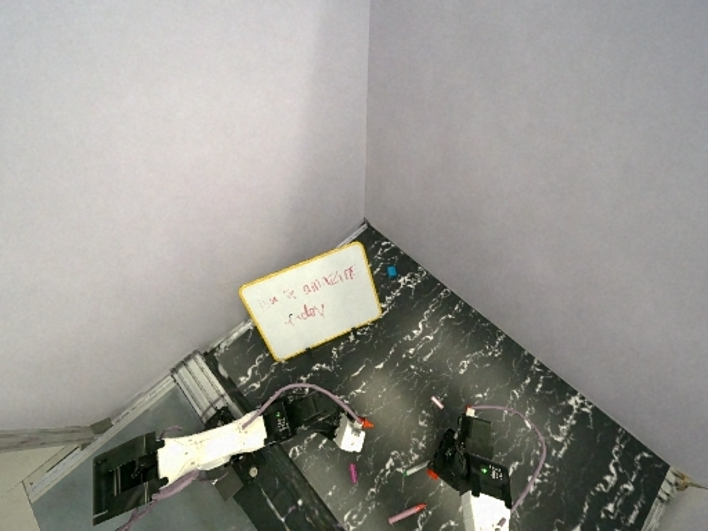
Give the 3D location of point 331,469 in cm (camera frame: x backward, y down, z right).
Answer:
(-79.6, 54.3, -6.1)

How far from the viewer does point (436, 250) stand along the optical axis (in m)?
0.927

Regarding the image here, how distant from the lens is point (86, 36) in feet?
1.139

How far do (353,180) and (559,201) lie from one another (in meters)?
0.561

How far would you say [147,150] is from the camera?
0.472m

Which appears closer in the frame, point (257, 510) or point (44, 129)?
point (44, 129)

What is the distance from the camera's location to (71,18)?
13.01 inches

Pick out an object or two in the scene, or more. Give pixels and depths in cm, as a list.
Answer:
- whiteboard [345,282]: 86.4 cm

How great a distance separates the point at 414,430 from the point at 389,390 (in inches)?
4.79

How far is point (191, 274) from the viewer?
71.5cm

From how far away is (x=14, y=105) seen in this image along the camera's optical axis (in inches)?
13.51

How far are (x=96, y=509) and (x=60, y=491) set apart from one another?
568 mm

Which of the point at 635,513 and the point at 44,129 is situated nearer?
the point at 44,129

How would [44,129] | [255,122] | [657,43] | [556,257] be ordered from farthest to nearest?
[556,257] > [255,122] > [44,129] > [657,43]

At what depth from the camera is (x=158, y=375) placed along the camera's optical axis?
0.890 metres

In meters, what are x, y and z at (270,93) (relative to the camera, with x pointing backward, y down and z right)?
(-0.549, -0.316, -0.154)

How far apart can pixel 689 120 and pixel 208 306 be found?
98.2cm

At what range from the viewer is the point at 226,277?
814 mm
